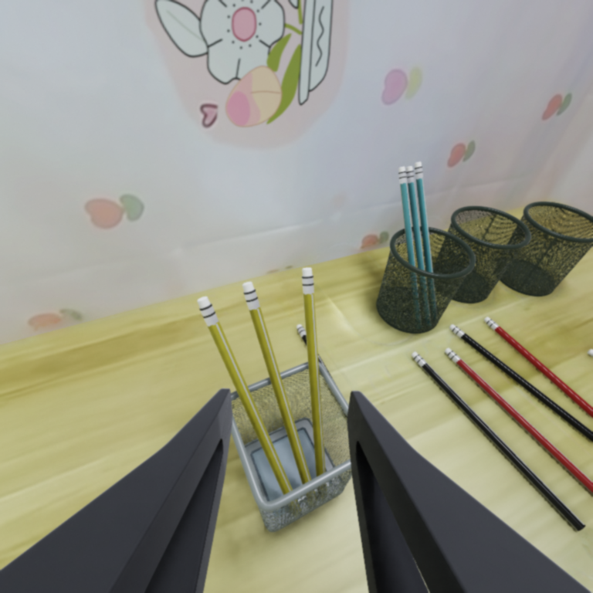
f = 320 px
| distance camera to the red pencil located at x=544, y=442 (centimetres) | 29.2 |
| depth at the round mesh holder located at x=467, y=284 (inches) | 15.7 |
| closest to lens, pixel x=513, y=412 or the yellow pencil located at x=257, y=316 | yellow pencil located at x=257, y=316 |
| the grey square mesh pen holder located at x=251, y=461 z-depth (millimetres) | 277 |
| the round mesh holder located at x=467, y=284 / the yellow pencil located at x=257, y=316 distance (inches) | 12.0 |
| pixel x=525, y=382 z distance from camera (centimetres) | 33.4 |
